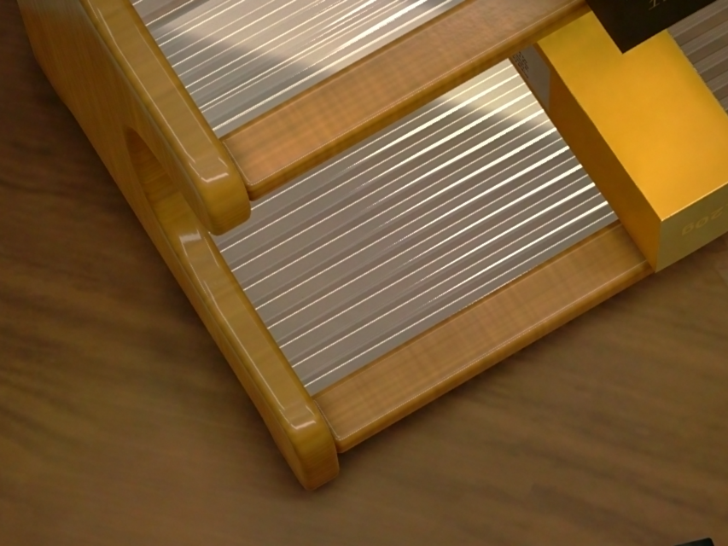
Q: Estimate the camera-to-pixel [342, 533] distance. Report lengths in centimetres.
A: 108.5
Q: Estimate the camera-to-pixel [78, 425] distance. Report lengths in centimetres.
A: 110.2
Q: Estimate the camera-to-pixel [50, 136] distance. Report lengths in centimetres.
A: 114.2
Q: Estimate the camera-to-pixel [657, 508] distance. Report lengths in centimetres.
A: 108.3
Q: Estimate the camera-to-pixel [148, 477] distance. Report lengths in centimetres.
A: 109.4
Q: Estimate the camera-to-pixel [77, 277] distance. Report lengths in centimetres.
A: 112.2
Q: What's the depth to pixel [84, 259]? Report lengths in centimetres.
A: 112.4
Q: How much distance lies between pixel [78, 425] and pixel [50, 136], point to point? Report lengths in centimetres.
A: 10.7
